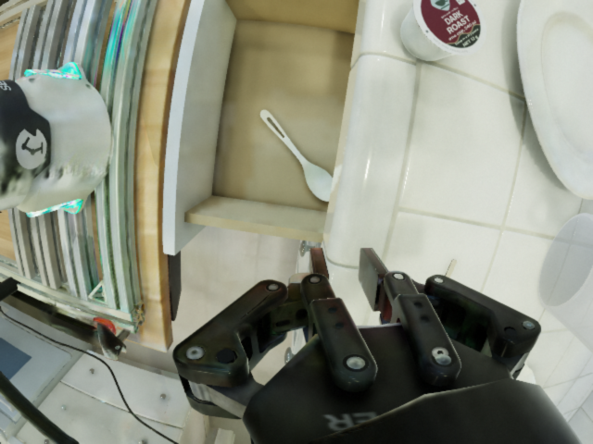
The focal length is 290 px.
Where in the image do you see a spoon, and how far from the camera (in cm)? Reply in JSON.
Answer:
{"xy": [315, 174], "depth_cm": 38.4}

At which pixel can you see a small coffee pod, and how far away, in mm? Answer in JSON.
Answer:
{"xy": [422, 28], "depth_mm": 125}

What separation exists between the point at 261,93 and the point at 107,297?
347 millimetres

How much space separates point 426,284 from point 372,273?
31mm

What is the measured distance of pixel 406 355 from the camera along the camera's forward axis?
7.9cm

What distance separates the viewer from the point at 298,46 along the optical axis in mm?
339

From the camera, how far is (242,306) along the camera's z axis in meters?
0.104

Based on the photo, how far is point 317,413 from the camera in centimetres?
6.0

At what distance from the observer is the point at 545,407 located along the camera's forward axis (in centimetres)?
3.0

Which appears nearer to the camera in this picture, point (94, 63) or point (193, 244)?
point (94, 63)

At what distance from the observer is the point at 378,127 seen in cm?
18.3

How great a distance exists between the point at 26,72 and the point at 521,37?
1.410 ft

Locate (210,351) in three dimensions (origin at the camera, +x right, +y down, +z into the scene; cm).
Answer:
(-2.6, 3.9, 7.9)

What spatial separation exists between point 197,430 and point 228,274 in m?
1.012

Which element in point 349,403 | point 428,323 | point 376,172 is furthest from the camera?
point 376,172

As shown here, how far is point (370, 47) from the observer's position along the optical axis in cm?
17.1

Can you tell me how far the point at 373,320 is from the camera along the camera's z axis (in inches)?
8.94

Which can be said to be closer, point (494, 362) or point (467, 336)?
point (494, 362)

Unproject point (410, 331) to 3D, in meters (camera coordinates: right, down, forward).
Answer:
(0.037, 0.035, 0.084)
